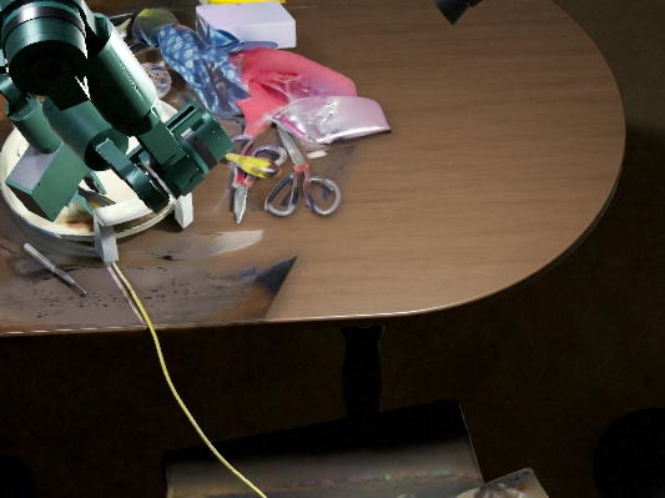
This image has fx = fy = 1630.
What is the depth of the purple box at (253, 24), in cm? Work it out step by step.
True span ≈ 15.5 cm
Edge pixels: (197, 24), (295, 24)
Span in pixels = 295 - 197 = 98 px
Distance from the camera = focal length × true span / span in pixels = 1630 × 15.5 / 98 = 257.8 cm
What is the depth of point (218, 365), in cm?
311.8
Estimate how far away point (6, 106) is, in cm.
206.3
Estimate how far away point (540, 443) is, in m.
3.016
